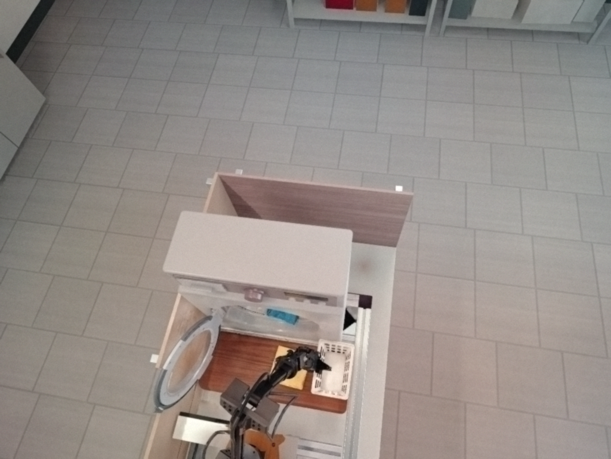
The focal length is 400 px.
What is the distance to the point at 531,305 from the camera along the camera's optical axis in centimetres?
207.5

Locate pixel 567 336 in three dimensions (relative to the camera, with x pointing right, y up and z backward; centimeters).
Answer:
(129.2, -52.6, -200.0)

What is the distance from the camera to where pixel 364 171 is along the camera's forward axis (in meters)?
2.49

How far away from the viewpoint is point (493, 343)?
6.595ft

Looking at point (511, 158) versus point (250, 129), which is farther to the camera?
point (250, 129)

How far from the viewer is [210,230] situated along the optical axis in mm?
868

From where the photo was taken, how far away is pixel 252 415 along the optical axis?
733 mm

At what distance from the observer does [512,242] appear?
222.8 cm

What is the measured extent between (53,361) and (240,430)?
1878 mm

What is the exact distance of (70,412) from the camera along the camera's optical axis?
201.5cm

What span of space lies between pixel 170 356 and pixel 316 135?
1.99m

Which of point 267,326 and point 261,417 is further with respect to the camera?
point 267,326

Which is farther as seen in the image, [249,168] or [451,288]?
[249,168]

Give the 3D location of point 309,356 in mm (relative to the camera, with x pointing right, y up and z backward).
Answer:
(10, -320, -1021)

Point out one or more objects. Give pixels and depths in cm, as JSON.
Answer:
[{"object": "washing machine door", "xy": [198, 343], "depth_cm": 102.5}, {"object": "white basket", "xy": [339, 360], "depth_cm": 118.9}, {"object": "washing machine soap drawer", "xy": [216, 287], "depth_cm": 86.6}]

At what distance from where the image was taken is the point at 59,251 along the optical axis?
2408 mm

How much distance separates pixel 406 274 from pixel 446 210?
46.1 cm

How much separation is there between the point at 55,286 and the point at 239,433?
204.6cm
